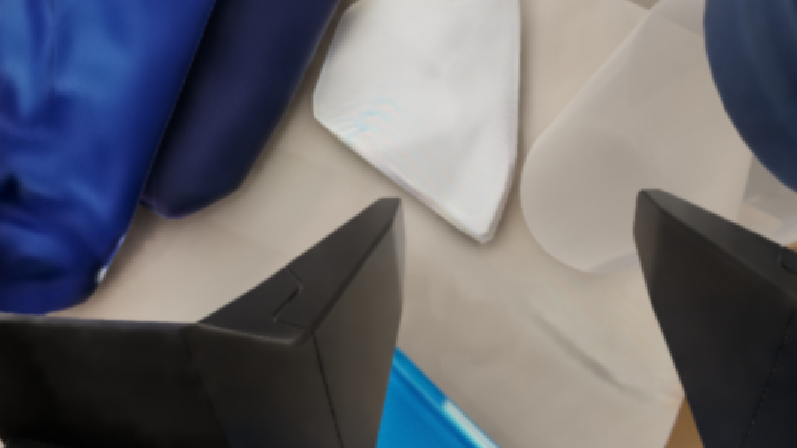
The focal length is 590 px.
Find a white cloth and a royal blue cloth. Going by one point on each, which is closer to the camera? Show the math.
White cloth: at (401, 43), depth ≈ 28.1 cm
Royal blue cloth: at (112, 11), depth ≈ 23.0 cm
Compare the depths: 23.0 < 28.1
Answer: royal blue cloth
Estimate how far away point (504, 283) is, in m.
0.292
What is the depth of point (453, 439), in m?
0.196
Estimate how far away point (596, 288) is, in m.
0.297
